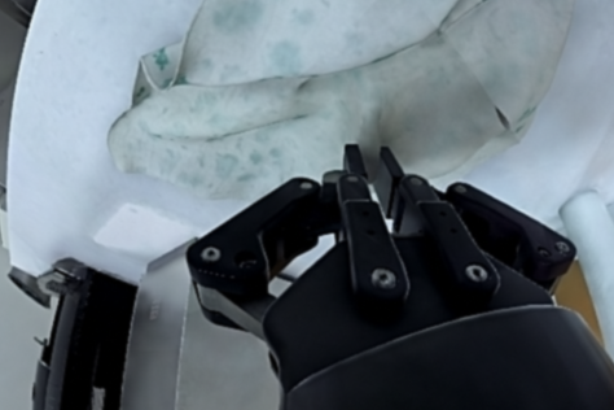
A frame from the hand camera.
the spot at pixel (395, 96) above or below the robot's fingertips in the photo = Above.
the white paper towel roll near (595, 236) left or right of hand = Right.
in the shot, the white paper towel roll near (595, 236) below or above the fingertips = Below.
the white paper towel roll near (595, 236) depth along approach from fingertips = 1.8 in.
